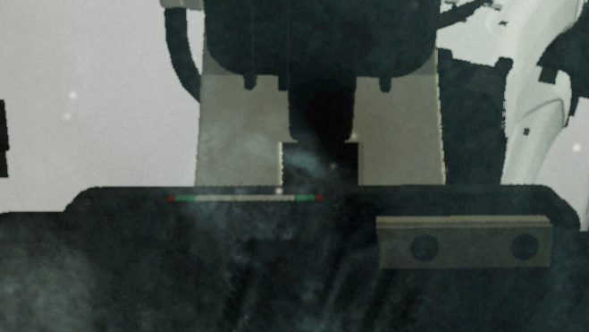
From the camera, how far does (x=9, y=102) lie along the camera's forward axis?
0.058m

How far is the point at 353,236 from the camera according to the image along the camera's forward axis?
0.061 m

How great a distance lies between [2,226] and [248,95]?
2.2 cm

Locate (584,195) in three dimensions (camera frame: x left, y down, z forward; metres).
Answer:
(-0.023, 0.002, 0.059)

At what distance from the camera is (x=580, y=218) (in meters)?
0.059

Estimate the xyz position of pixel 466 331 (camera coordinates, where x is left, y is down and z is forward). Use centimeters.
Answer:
(-1.4, 1.4, 6.3)

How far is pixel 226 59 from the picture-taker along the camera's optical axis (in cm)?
5.7

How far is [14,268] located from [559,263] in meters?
0.044

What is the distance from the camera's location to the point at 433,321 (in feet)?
0.205

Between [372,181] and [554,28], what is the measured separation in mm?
18

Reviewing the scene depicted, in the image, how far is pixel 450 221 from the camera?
0.060 metres

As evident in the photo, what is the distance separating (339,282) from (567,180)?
2.0 cm

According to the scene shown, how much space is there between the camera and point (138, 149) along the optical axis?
0.059 m

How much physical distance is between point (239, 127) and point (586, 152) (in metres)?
0.027

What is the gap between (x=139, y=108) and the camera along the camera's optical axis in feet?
0.191

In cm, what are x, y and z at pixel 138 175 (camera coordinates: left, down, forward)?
(1.2, 0.1, 6.0)

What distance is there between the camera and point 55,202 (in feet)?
0.199

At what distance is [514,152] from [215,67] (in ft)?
0.077
